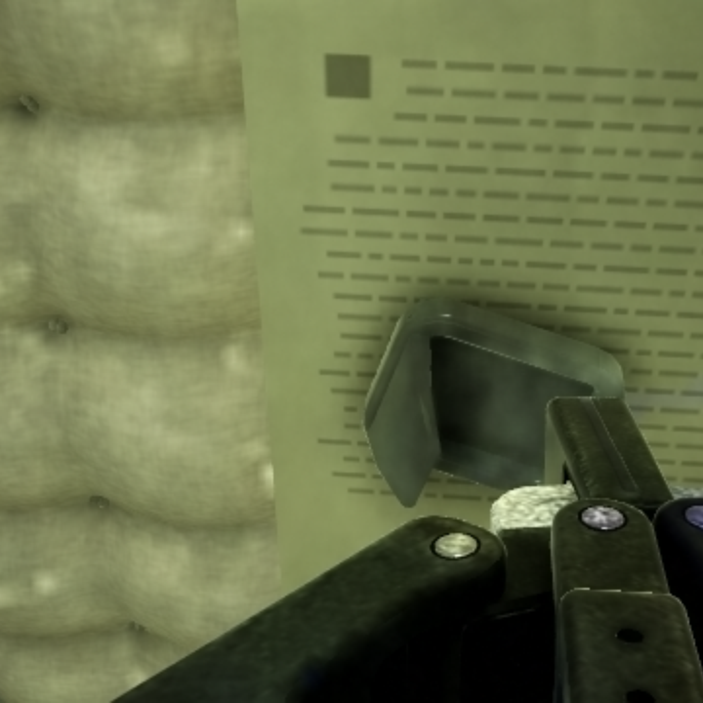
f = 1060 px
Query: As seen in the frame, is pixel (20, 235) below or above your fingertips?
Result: In the frame, pixel (20, 235) is above the fingertips.
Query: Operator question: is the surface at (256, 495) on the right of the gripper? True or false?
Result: false
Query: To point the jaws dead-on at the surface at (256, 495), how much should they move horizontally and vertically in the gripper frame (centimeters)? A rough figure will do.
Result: Move the gripper 7 centimeters to the left and 8 centimeters down.
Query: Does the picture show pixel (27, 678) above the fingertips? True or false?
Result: False.
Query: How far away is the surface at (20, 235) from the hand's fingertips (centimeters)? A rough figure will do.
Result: 18 centimeters, roughly.
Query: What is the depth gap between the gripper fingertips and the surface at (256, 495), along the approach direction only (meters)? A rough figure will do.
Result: Still 0.13 meters.
